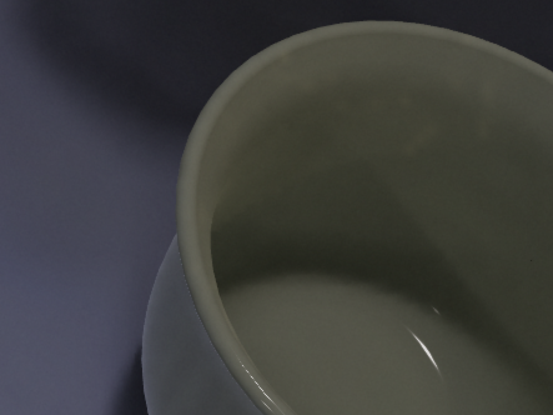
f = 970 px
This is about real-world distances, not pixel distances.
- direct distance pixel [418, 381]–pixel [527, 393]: 2.1 centimetres
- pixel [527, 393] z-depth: 18.6 centimetres
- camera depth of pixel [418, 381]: 19.5 centimetres
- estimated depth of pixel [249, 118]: 14.8 centimetres
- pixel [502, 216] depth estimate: 18.3 centimetres
